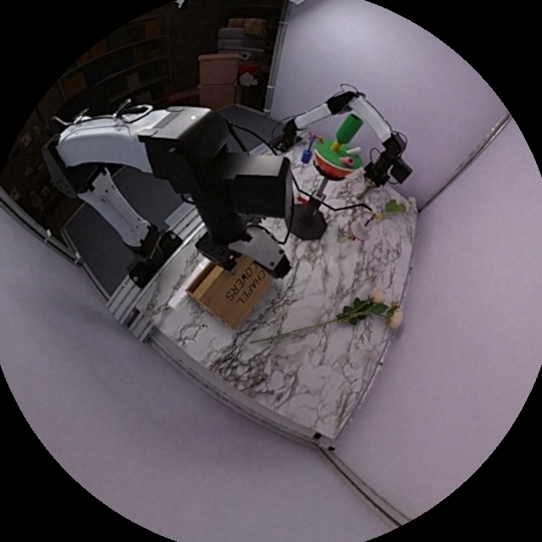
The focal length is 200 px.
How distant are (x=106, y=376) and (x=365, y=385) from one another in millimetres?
641

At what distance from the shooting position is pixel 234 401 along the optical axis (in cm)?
48.5

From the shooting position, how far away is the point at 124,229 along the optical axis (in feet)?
1.10

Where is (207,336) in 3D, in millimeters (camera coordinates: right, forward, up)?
(-165, 480, -172)

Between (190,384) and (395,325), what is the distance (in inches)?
24.74

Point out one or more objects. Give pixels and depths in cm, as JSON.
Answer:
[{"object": "pale roses", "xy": [396, 318], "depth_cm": 50.4}, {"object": "orange bowl", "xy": [335, 171], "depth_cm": 39.0}, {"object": "green hollow cylinder", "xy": [343, 135], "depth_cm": 33.7}]

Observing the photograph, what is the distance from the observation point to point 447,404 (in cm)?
22.1

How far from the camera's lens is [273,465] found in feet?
0.84

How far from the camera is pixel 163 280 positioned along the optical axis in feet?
1.68

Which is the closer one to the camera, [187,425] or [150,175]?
[187,425]

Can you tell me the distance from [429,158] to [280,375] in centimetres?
110.6

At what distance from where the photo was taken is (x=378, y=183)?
0.64 meters

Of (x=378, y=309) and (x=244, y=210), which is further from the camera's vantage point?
(x=378, y=309)

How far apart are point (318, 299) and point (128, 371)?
0.52m

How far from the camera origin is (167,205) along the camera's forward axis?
0.61 metres

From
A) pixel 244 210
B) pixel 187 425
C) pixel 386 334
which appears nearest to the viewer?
pixel 244 210

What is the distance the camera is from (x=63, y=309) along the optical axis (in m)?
0.23

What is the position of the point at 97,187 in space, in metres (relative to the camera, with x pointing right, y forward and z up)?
(-0.301, 0.228, 0.145)
